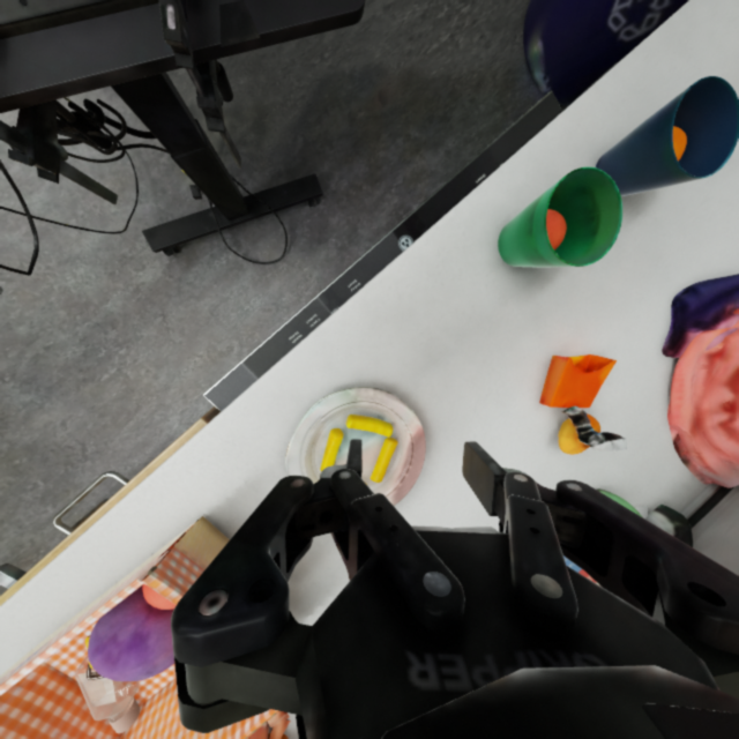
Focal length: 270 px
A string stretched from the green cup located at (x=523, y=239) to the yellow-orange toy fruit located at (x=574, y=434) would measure 24cm.
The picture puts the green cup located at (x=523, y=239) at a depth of 26cm.
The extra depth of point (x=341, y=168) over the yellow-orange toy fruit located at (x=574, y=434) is 71cm.
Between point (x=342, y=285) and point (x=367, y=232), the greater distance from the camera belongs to point (x=367, y=232).
